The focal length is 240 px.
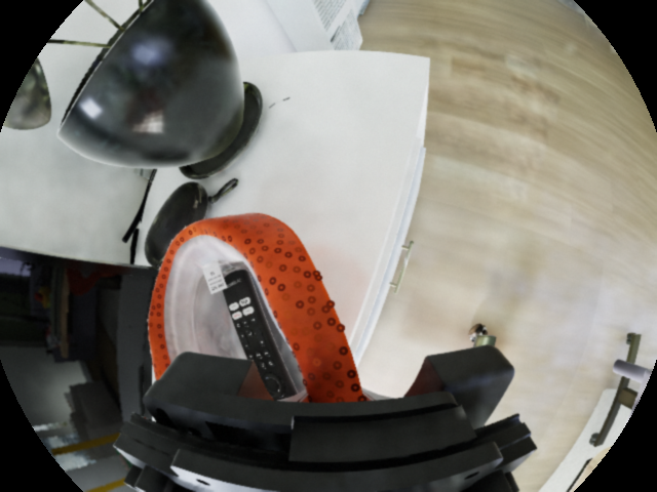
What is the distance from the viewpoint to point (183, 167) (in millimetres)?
325

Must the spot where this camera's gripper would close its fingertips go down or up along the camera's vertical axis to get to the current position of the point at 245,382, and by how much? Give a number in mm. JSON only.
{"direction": "up", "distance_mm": 69}

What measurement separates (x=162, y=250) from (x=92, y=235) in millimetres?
255

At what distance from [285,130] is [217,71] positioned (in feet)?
0.42

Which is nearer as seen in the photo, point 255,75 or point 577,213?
point 255,75

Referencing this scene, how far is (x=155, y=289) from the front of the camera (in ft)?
0.60

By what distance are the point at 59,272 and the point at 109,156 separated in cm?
13.6

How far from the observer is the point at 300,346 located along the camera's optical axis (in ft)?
0.38

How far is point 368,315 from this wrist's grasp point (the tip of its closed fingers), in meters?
0.30

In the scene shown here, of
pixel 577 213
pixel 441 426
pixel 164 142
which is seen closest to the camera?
pixel 441 426

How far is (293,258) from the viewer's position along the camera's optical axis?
13.9 centimetres

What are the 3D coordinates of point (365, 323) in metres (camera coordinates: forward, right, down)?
(0.429, 0.070, 0.145)

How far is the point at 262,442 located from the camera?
3.4 centimetres

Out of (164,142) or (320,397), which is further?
(164,142)

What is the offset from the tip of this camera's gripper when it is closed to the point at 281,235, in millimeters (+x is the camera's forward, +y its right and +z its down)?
(17, -33, -103)

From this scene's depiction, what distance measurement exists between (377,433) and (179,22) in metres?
0.27

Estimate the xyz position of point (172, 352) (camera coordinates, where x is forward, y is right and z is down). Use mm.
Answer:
(178, -148, 101)

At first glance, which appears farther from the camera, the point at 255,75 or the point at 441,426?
the point at 255,75

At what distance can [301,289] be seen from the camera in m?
0.13

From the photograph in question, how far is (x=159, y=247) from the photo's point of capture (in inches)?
10.89

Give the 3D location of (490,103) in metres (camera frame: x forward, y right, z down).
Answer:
(0.758, 0.718, -0.636)

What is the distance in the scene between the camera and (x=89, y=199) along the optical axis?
296 millimetres

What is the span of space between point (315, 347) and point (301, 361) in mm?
12

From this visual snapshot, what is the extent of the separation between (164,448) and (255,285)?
0.21 meters

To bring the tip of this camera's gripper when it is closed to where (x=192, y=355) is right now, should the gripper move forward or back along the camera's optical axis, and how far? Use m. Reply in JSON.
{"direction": "back", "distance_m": 0.092}

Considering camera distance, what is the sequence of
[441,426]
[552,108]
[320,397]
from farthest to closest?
[552,108] > [320,397] > [441,426]

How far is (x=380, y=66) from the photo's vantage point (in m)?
0.26
